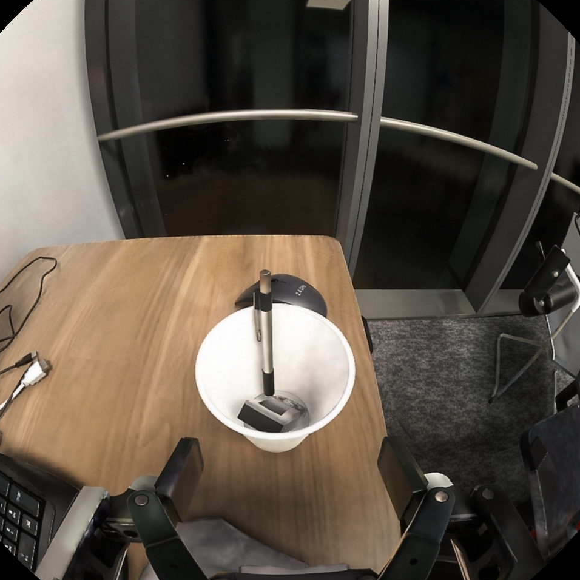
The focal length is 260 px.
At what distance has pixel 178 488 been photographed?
72 mm

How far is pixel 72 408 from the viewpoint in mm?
194

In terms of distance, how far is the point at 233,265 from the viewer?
377 mm

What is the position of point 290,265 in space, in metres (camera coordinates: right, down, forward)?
(0.001, -0.036, 0.380)

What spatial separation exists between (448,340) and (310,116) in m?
1.21

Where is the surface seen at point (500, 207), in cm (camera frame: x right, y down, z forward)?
(113.0, -43.8, 104.7)

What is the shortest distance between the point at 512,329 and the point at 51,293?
6.632 ft

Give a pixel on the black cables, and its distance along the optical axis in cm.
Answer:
[29, 359], 21.8 cm

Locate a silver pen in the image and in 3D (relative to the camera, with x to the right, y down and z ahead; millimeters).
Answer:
(269,389), at (-17, 80, 201)

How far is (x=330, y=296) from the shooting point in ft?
1.09

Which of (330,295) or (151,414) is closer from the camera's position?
(151,414)

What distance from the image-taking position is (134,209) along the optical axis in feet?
3.44

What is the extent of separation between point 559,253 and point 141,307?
1.556 ft

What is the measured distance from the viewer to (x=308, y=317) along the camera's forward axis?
169mm

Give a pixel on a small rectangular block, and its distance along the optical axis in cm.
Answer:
(269, 421), 14.3 cm

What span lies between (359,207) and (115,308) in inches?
32.10

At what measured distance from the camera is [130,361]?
24.8 centimetres

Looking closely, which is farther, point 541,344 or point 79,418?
point 541,344

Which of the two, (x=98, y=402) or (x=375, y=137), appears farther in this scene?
(x=375, y=137)

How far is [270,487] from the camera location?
0.556 feet
